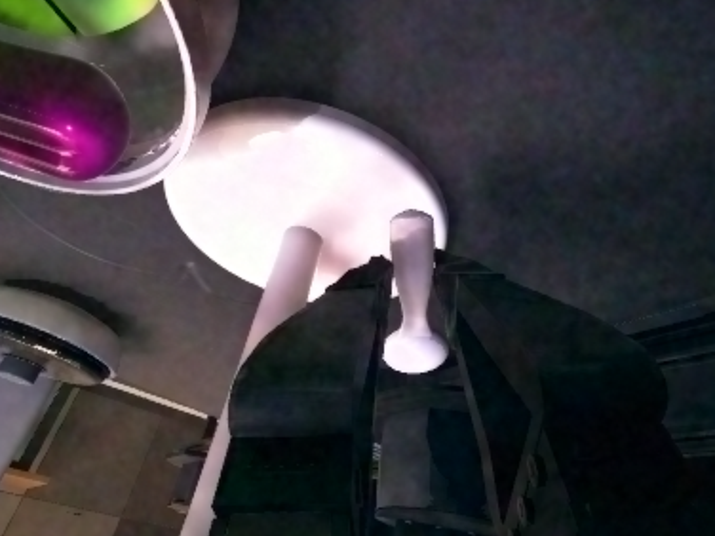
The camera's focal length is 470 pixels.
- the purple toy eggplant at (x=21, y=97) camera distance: 5 in
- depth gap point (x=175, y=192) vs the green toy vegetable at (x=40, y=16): 3 in
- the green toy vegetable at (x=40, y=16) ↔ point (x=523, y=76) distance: 6 in
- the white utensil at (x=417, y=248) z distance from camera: 5 in
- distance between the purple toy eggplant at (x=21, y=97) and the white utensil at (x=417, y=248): 4 in
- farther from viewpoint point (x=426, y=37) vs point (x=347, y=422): point (x=426, y=37)
